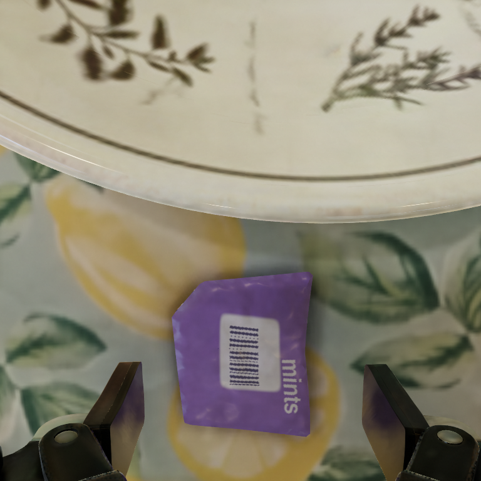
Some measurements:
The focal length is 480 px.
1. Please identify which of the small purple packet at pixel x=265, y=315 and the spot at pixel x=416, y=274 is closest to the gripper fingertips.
The small purple packet.
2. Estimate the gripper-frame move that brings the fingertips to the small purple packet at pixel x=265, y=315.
0.6 centimetres right / 1.3 centimetres up / 2.7 centimetres forward.
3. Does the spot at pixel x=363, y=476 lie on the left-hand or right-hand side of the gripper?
Right.
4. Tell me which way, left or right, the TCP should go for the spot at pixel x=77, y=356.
Left.
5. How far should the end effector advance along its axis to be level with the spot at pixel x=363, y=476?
3.5 centimetres.
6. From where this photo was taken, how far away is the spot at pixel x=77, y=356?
19.4 centimetres.
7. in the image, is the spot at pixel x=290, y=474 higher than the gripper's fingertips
No.
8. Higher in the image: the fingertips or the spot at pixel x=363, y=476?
The fingertips.
